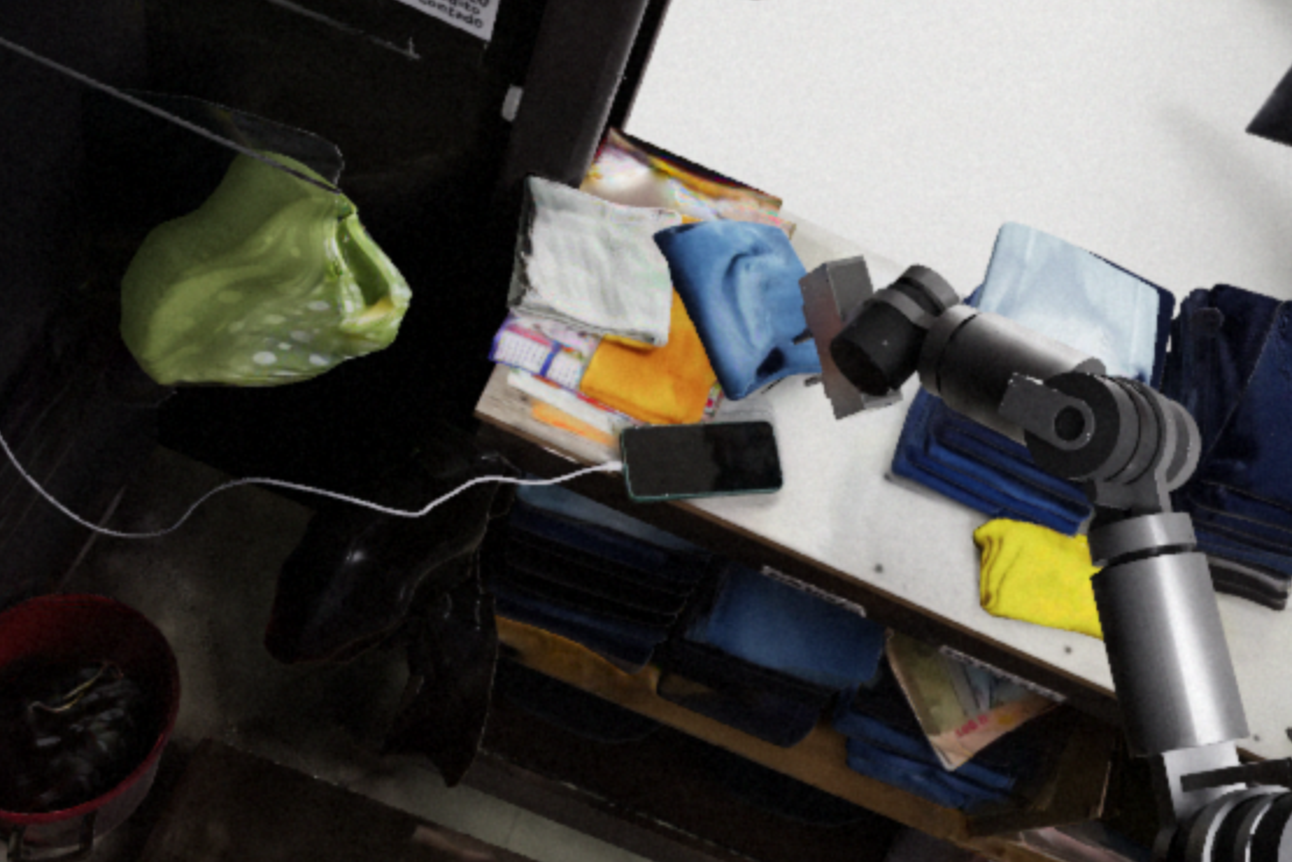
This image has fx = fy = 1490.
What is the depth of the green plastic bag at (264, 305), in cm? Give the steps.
Physical size ≈ 21.4 cm
Opposite edges: (186, 216), (324, 372)
Apparent size = √((324 - 186)² + (372 - 216)²) = 208 px
Depth = focal length · physical size / apparent size = 1490 · 21.4 / 208 = 153.3 cm
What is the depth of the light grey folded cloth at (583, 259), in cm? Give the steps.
Physical size ≈ 16.4 cm
Opposite edges: (516, 246), (670, 276)
Apparent size = √((670 - 516)² + (276 - 246)²) = 157 px
Depth = focal length · physical size / apparent size = 1490 · 16.4 / 157 = 155.6 cm
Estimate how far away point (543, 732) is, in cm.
226.6
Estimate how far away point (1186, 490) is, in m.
1.49
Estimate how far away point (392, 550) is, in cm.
157.2
